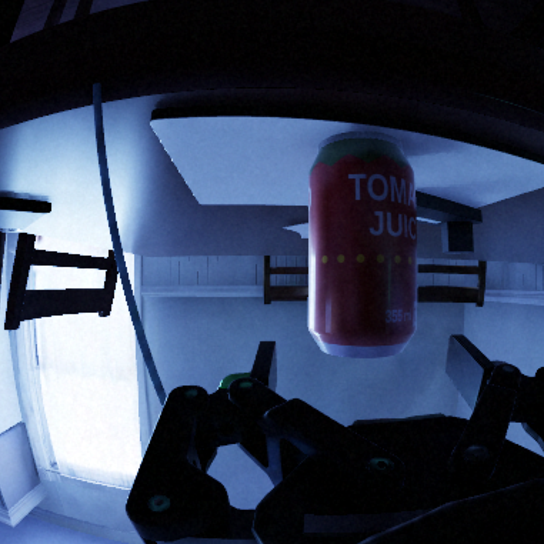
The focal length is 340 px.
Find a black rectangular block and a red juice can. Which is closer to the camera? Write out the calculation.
Black rectangular block: pixel (434, 209), depth ≈ 29.4 cm
Red juice can: pixel (370, 266), depth ≈ 16.7 cm
Comparison: 16.7 < 29.4
Answer: red juice can
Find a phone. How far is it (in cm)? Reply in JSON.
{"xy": [32, 212], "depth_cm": 27.8}
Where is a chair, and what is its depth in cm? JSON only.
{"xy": [53, 299], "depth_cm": 72.8}
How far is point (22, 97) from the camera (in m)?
0.120
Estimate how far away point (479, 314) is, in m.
1.629
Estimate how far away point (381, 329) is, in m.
0.168
